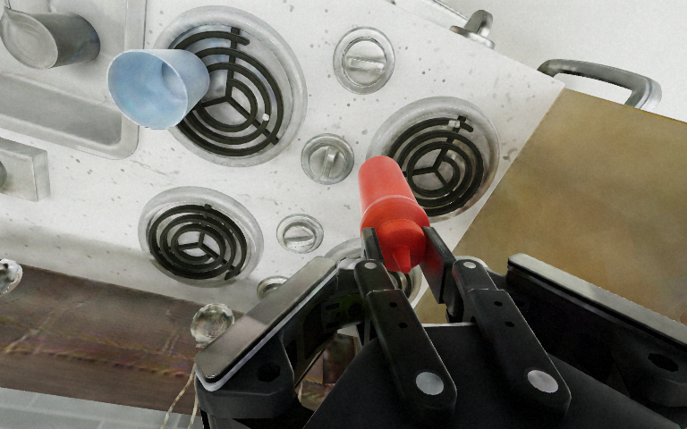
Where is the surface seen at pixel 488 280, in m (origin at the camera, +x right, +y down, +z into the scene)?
(0.052, 0.023, 0.117)

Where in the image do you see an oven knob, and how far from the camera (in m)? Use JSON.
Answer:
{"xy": [476, 25], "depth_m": 0.313}

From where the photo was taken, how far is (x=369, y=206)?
178 mm

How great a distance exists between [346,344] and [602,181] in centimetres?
35.3

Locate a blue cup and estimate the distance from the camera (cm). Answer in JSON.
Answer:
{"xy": [133, 75], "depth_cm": 23.1}

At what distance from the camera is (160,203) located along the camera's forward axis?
1.100ft

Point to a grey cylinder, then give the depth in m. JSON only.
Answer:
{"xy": [56, 43], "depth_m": 0.274}

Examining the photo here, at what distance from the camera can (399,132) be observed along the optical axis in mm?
312

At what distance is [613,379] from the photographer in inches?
3.65

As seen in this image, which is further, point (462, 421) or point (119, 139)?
point (119, 139)

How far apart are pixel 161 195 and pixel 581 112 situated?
396mm

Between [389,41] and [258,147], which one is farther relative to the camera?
[258,147]

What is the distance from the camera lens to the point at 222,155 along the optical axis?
0.314 meters

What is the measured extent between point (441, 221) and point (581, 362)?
25.9 centimetres

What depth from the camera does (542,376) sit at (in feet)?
0.239

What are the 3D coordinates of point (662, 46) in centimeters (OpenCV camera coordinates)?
(77.9, -41.2, 80.4)

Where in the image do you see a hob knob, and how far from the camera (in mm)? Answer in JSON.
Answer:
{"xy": [367, 63], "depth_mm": 266}

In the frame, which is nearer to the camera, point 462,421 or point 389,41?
point 462,421

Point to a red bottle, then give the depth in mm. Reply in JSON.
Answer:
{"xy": [401, 226], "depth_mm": 157}

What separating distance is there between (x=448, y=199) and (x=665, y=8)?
89.5 centimetres

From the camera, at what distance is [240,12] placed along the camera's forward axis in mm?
256

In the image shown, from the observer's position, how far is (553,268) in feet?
0.383
